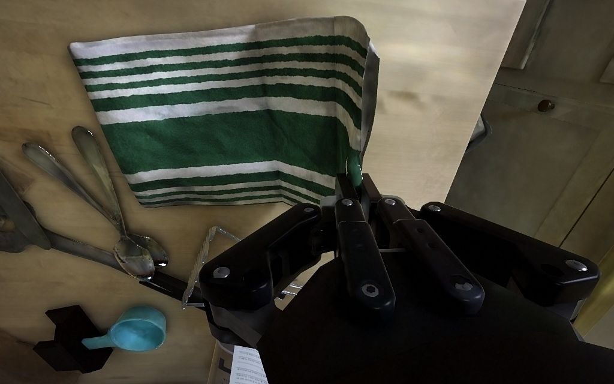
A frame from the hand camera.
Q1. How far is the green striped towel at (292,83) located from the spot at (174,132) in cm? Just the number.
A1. 13.1

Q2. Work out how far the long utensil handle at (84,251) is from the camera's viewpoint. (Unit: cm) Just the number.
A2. 33.9

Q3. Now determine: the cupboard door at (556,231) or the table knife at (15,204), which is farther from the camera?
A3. cupboard door

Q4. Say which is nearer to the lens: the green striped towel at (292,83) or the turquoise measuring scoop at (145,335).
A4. green striped towel

